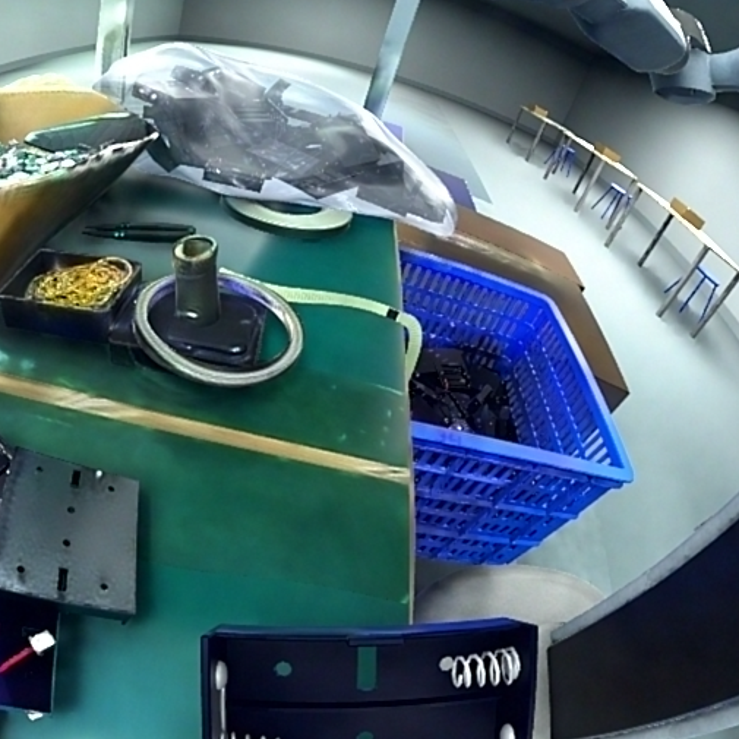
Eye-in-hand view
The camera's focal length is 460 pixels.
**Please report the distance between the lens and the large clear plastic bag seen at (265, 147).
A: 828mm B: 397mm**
B

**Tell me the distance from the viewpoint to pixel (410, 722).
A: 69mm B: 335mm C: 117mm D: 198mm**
A

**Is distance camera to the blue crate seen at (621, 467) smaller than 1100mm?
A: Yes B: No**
A

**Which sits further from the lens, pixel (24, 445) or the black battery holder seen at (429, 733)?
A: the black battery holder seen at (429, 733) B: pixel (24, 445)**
B

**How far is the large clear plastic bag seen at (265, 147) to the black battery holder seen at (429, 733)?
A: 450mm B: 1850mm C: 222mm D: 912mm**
A

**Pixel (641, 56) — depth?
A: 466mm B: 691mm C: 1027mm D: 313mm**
D

